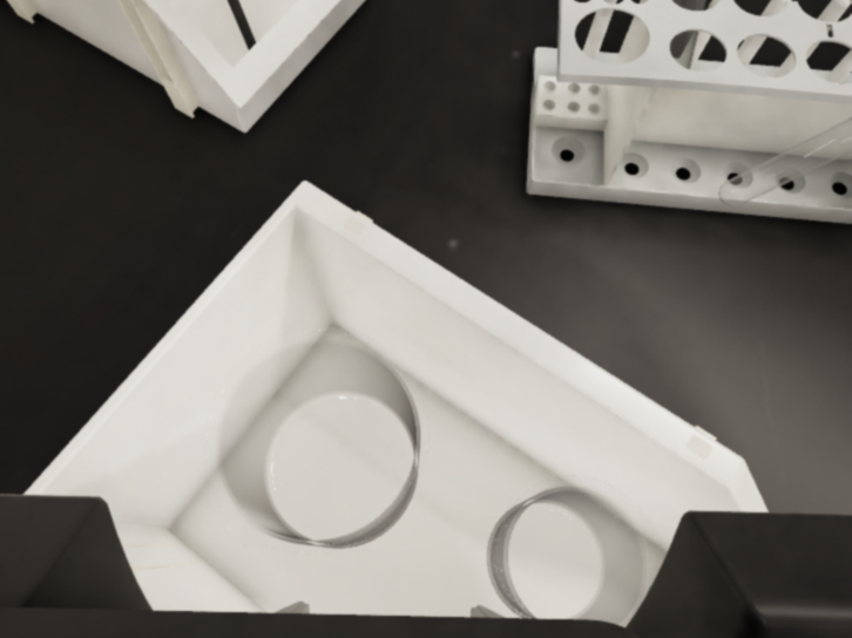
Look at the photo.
How far is the black tripod stand @ [231, 0] in front of your fingers, counting only the gripper's forward direction? [inches] Leave out the unit. -> 10.7
Distance, please: fingertips to the glass tube @ [783, 167]. [inches] Leave out the unit. -> 11.2
am I lined up on the tall beaker @ [329, 407] to within 1 inch -> No
How far away from the viewer does the tall beaker @ [329, 407] sit? [inches] Leave out the unit. -> 12.3
sideways + vertical offset from gripper axis to the black tripod stand @ [231, 0]
[inches] Leave out the unit. Count right and up as positive. -> [-3.5, +5.4]
Say whether point [703, 396] is less than 6 inches from the pincer tips. -> No
Point [585, 413]: lateral and vertical shift needed to align the TCP? [inches] Leave out the unit. Use signs: + is right and up. -> [+2.5, +0.2]
